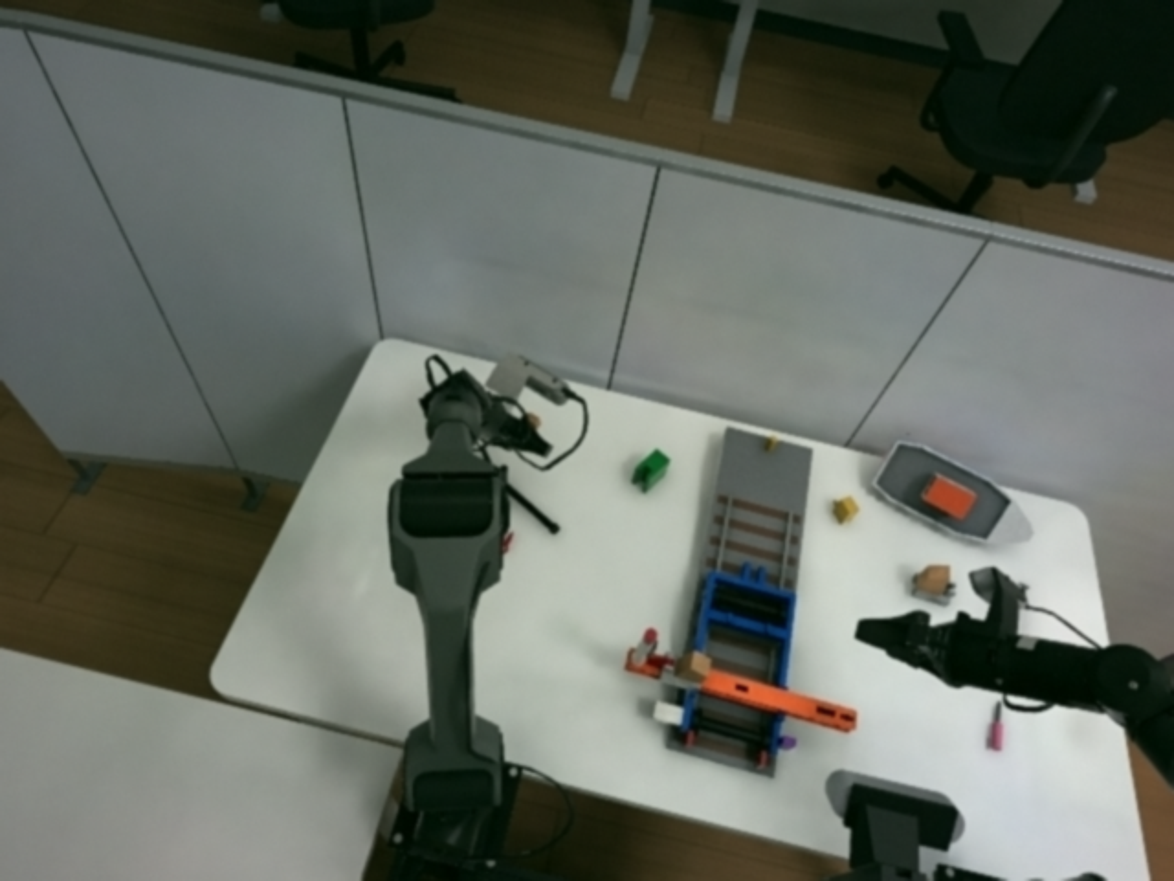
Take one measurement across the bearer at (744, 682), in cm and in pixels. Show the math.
Real size ≈ 29.1 cm
Opposite edges: (634, 647), (856, 718)
Apparent size = sqrt((856 - 634)^2 + (718 - 647)^2) = 233 px
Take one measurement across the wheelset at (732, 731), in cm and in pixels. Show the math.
Real size ≈ 10.2 cm
Opposite edges: (689, 720), (771, 742)
Apparent size = sqrt((771 - 689)^2 + (742 - 720)^2) = 85 px
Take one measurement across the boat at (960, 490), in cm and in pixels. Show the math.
Real size ≈ 9.8 cm
Opposite edges: (942, 526), (972, 468)
Apparent size = sqrt((972 - 942)^2 + (526 - 468)^2) = 65 px
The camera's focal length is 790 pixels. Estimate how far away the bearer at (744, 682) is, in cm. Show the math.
Distance from the camera = focal length * real size / apparent size = 790 * 29.1 / 233 = 98.7 cm
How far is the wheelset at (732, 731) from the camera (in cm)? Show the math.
Distance from the camera = focal length * real size / apparent size = 790 * 10.2 / 85 = 94.8 cm
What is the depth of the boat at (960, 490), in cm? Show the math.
Distance from the camera = focal length * real size / apparent size = 790 * 9.8 / 65 = 119.1 cm
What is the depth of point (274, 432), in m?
1.650
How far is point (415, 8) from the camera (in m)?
2.405
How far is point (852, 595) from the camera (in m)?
1.131
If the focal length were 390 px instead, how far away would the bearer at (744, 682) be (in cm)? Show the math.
Distance from the camera = focal length * real size / apparent size = 390 * 29.1 / 233 = 48.7 cm
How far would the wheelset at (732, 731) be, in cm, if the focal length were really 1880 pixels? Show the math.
Distance from the camera = focal length * real size / apparent size = 1880 * 10.2 / 85 = 225.6 cm
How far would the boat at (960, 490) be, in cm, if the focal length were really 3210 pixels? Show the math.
Distance from the camera = focal length * real size / apparent size = 3210 * 9.8 / 65 = 484.0 cm
